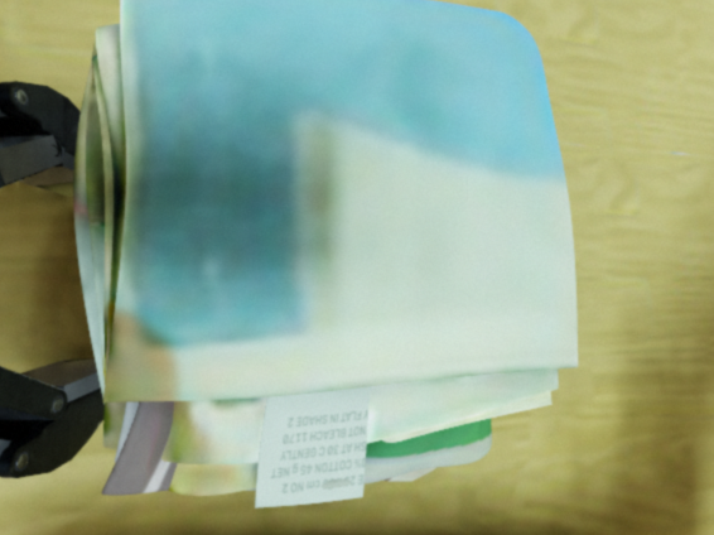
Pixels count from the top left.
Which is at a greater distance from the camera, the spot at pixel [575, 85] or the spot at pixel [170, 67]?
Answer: spot at pixel [575, 85]
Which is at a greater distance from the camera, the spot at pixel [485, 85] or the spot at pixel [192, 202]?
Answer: spot at pixel [485, 85]
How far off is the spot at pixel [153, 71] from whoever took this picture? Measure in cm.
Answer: 7.9
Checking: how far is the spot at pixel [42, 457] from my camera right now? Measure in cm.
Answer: 9.3
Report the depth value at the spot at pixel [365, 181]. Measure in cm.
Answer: 9.7
